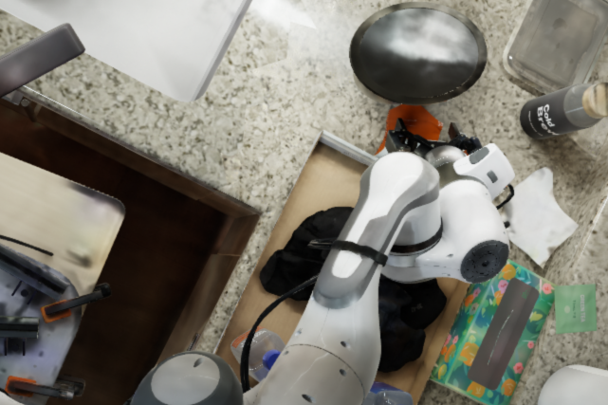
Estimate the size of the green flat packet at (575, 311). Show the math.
True span ≈ 7.5 cm
Edge pixels: (574, 285), (576, 331)
Span in the image = √((576 - 574)² + (331 - 285)²) = 46 px
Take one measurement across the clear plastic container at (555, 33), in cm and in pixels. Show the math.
True span ≈ 13.9 cm
Edge pixels: (523, 18), (597, 52)
Span in the image = √((597 - 523)² + (52 - 18)²) = 81 px
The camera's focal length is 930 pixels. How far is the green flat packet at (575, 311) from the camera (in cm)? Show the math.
Depth = focal length × true span / span in the image = 930 × 7.5 / 46 = 151.6 cm
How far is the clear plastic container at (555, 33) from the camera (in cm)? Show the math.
Depth = focal length × true span / span in the image = 930 × 13.9 / 81 = 159.6 cm
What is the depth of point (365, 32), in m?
1.378
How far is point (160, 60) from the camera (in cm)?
152.8
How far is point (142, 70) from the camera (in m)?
1.519
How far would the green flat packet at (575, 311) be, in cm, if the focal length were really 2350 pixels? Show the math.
Depth = focal length × true span / span in the image = 2350 × 7.5 / 46 = 383.2 cm
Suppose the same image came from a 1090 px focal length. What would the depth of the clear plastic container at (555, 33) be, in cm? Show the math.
Depth = focal length × true span / span in the image = 1090 × 13.9 / 81 = 187.0 cm
